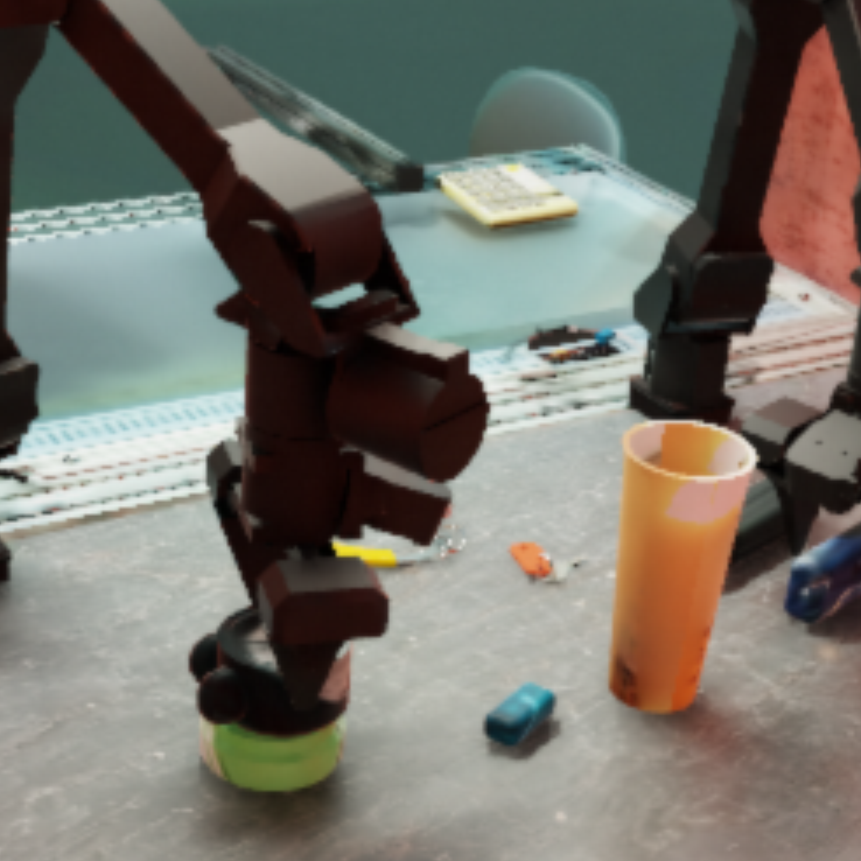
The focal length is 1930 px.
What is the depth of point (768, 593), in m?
1.340
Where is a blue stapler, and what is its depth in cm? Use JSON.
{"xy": [810, 596], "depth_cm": 129.1}
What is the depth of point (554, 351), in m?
1.667
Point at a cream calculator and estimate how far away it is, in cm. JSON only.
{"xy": [523, 190], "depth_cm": 195.8}
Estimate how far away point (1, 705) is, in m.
1.143
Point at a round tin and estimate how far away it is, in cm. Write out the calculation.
Location: (236, 757)
Endpoints: (200, 751), (342, 755)
Apparent span = sqrt((342 - 200)^2 + (755 - 751)^2) = 142 px
True span: about 8.1 cm
Depth = focal length * true span / apparent span = 1930 * 8.1 / 142 = 110.1 cm
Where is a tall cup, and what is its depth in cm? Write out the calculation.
Location: (666, 589)
Endpoints: (672, 710), (691, 420)
Apparent span = sqrt((691 - 672)^2 + (710 - 420)^2) = 291 px
True span: about 17.9 cm
Depth = focal length * true span / apparent span = 1930 * 17.9 / 291 = 118.7 cm
